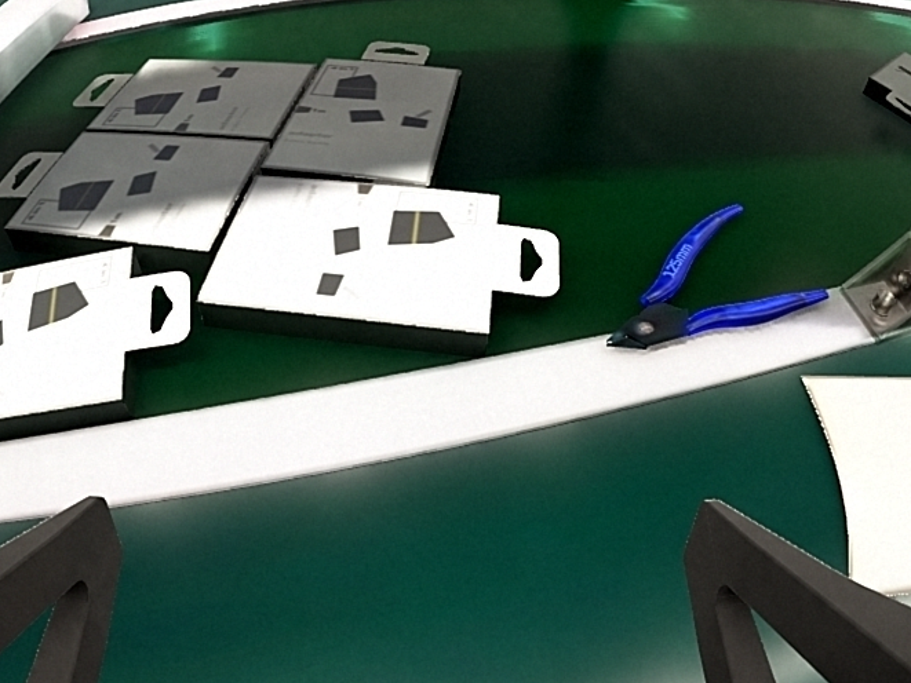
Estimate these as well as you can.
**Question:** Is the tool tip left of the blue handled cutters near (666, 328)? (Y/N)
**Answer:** Y

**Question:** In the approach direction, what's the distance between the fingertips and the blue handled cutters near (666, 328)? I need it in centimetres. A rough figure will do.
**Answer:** ~19 centimetres

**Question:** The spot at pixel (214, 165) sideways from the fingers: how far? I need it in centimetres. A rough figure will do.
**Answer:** 11 centimetres to the left

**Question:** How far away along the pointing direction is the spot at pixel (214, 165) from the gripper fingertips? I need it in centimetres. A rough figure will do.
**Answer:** ~29 centimetres

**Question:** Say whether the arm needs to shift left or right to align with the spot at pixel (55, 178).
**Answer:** left

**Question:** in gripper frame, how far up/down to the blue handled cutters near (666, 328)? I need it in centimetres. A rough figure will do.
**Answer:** 6 centimetres down

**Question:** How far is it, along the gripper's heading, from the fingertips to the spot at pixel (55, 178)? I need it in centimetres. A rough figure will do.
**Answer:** ~29 centimetres

